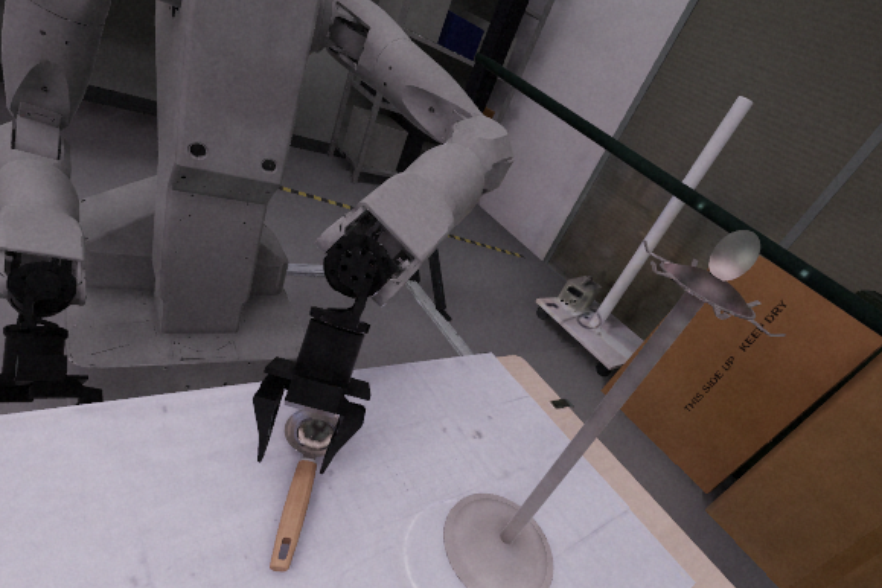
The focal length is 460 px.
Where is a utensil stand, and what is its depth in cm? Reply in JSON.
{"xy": [520, 573], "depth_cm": 52.5}
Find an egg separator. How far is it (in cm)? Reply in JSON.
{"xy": [313, 434], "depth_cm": 56.9}
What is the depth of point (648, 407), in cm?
211.3
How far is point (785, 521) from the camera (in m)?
1.675
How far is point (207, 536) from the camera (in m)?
0.431
